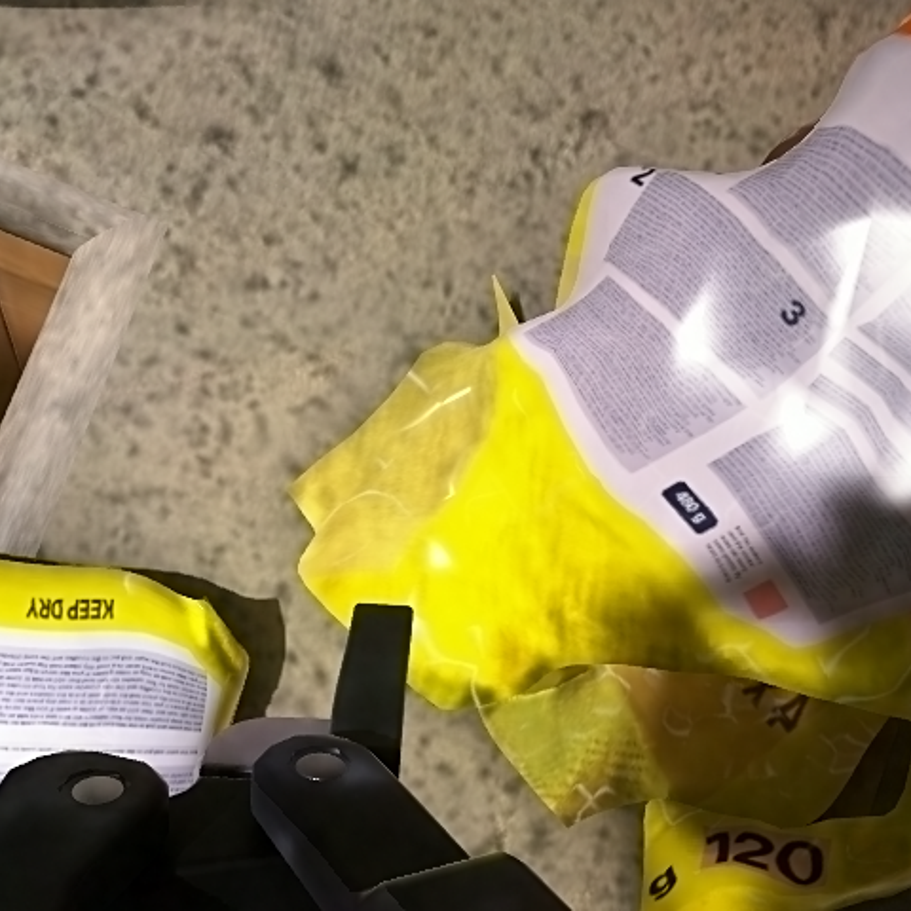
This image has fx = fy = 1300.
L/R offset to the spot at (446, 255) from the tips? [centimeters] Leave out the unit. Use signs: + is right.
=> -3.4
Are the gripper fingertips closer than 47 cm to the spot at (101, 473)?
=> yes
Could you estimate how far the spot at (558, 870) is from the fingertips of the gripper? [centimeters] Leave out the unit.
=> 22.1
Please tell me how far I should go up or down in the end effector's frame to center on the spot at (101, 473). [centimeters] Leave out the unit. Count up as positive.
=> -3.1
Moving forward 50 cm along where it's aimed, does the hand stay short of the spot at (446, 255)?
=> no
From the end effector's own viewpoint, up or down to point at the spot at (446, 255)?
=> up
